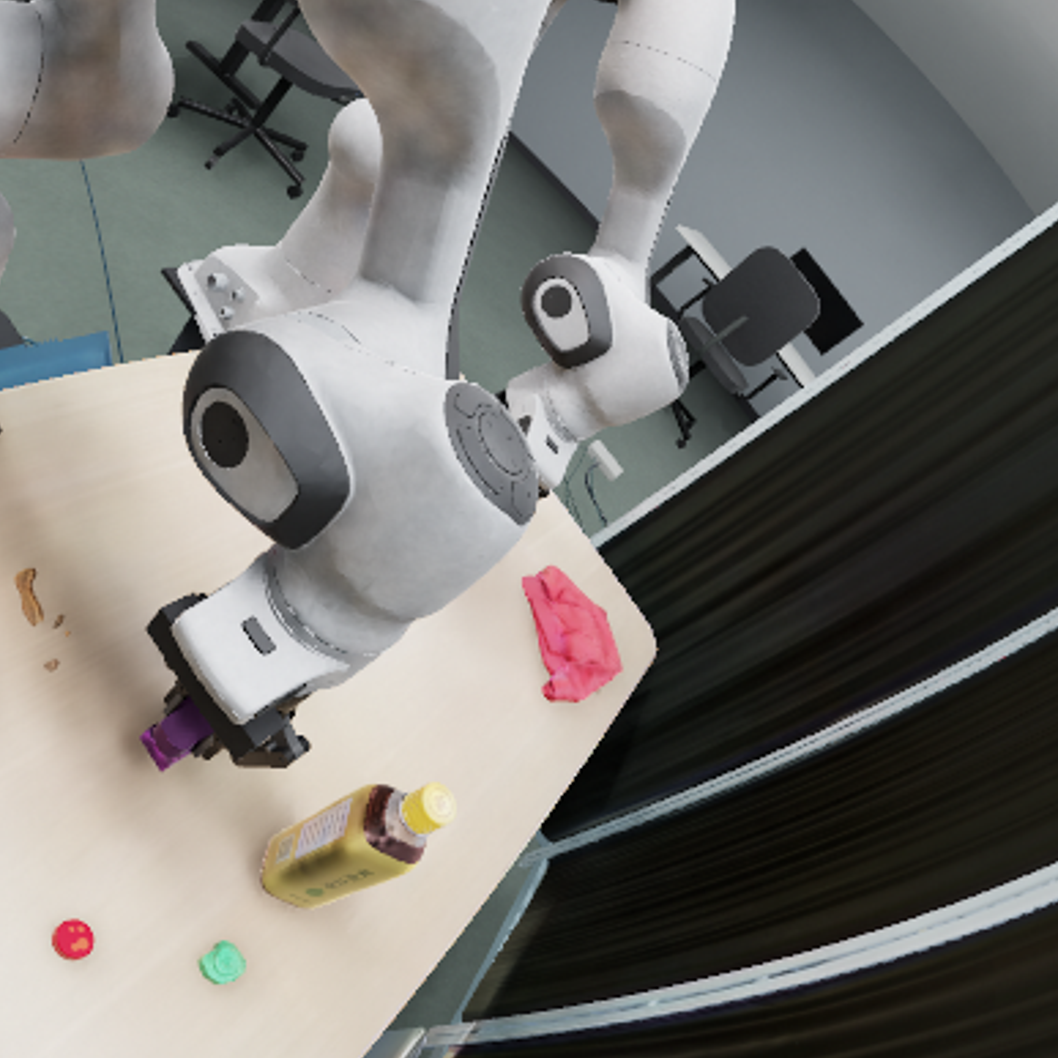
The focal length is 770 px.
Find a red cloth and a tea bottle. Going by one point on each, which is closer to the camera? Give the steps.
Red cloth: pixel (561, 632), depth ≈ 101.1 cm
Tea bottle: pixel (329, 840), depth ≈ 52.2 cm
Compare the depths: 52.2 < 101.1
Answer: tea bottle
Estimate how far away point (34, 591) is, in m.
0.58
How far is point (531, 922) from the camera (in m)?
1.37
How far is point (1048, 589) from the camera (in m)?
0.87
